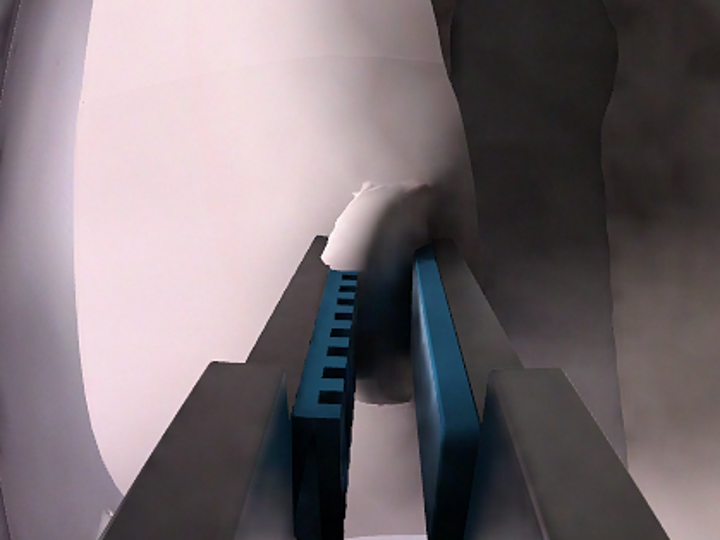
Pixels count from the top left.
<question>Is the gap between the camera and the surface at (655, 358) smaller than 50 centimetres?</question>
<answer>yes</answer>
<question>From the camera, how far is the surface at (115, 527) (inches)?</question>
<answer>The range from the camera to the surface at (115, 527) is 0.9 inches.</answer>
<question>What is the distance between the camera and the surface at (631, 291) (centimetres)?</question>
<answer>In camera coordinates, the surface at (631, 291) has a depth of 24.5 centimetres.</answer>
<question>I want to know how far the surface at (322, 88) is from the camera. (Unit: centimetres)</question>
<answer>From the viewpoint of this photo, the surface at (322, 88) is 8.5 centimetres away.</answer>
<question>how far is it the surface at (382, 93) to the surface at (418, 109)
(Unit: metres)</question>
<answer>The distance separating the surface at (382, 93) and the surface at (418, 109) is roughly 0.007 metres.</answer>
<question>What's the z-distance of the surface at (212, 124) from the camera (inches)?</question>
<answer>Looking through the camera, the surface at (212, 124) is about 3.8 inches away.</answer>
